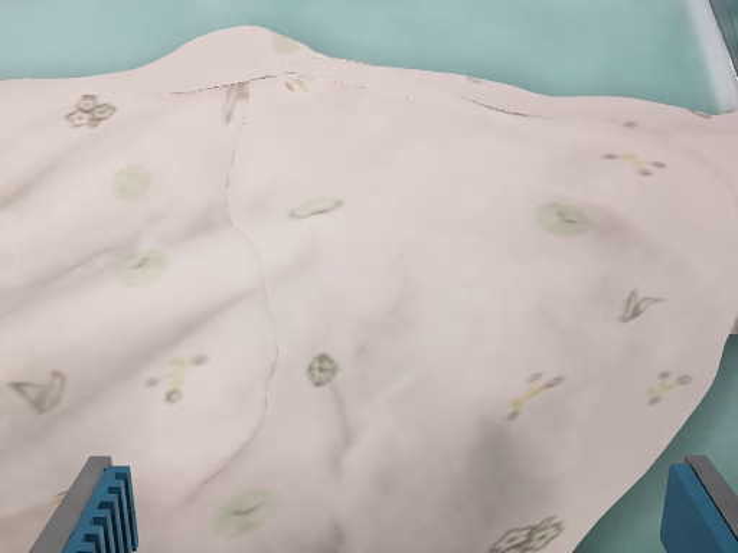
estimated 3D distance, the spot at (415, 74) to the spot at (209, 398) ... 4.7 inches
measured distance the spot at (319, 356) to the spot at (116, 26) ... 6.1 inches
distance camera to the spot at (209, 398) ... 7.9 inches
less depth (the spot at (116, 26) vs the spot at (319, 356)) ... the spot at (319, 356)
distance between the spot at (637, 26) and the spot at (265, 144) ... 5.5 inches
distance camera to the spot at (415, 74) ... 10.2 inches
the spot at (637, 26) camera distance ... 11.6 inches
